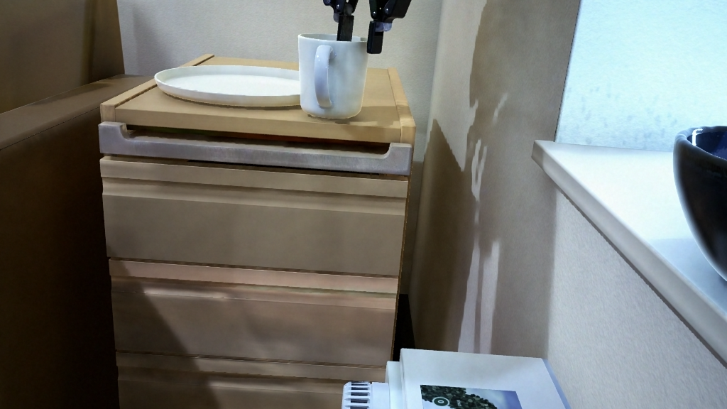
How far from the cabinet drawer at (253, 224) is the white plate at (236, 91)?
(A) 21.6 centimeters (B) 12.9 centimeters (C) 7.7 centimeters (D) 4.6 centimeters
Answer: (A)
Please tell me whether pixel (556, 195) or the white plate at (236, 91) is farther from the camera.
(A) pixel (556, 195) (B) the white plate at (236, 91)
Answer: (B)
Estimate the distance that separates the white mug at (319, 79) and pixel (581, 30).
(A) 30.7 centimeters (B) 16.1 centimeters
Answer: (A)
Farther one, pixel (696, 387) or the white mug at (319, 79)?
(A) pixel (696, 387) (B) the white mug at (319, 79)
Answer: (B)
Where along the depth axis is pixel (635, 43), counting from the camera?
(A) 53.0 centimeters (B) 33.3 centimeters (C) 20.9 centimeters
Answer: (A)
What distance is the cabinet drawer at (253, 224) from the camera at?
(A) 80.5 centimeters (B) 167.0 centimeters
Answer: (A)
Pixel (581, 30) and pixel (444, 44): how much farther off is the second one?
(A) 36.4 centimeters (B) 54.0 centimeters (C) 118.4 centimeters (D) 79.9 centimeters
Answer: (D)
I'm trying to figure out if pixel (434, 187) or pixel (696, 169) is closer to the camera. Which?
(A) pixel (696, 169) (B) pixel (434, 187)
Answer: (A)
